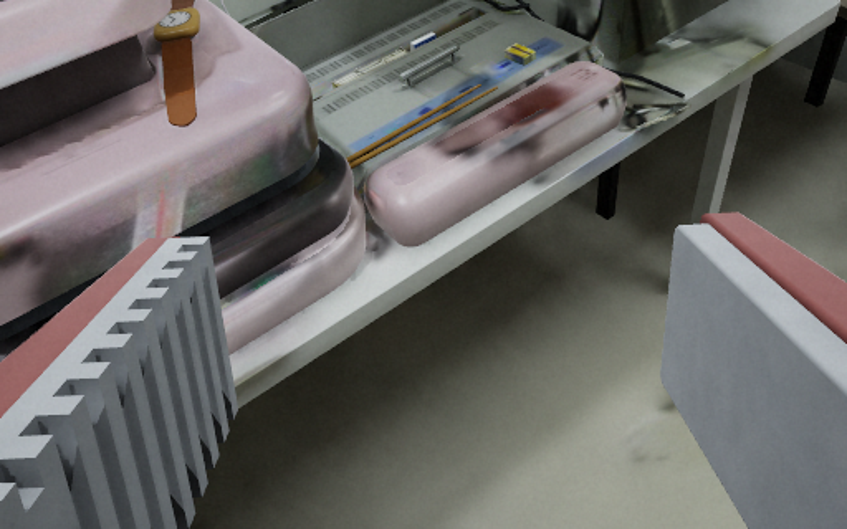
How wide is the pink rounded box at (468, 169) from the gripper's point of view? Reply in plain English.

The pink rounded box at (468, 169) has a width of 94mm.

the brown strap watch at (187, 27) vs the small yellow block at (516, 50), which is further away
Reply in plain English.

Depth comparison of the brown strap watch at (187, 27) and the small yellow block at (516, 50): the farther is the small yellow block.

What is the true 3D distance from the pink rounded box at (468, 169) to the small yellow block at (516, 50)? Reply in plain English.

As the crow flies, the pink rounded box at (468, 169) to the small yellow block at (516, 50) is 230mm.

